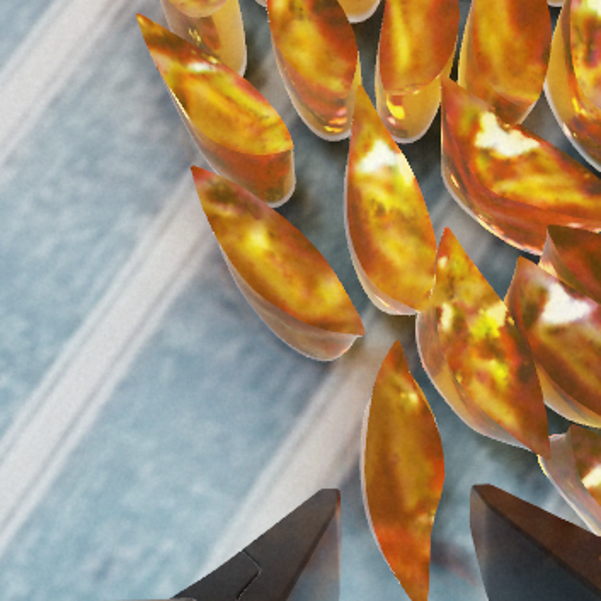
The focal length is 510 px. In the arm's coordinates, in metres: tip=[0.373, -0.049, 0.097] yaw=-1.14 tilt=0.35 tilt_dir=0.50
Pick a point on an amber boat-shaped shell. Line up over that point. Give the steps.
Amber boat-shaped shell: pixel (397, 515)
Spot straight below the gripper: (400, 498)
Gap right in the image ≈ -0.001 m
Gap up in the image ≈ -0.004 m
Image right, in the arm's axes = (cos(yaw), sin(yaw)) = (cos(-1.14), sin(-1.14)) = (0.418, -0.909)
Image up, in the arm's axes = (-sin(yaw), cos(yaw)) = (0.909, 0.418)
Move = gap right · image right + gap up · image up = -0.001 · (0.418, -0.909) + (-0.004) · (0.909, 0.418) = (-0.004, -0.001) m
Target = tip + move = (0.373, -0.049) + (-0.004, -0.001) = (0.369, -0.050) m
Distance to move = √((-0.004)² + (-0.001)²) = 0.004 m
Lined up before moving (within 0.02 m)? 0.004 < 0.02, so yes
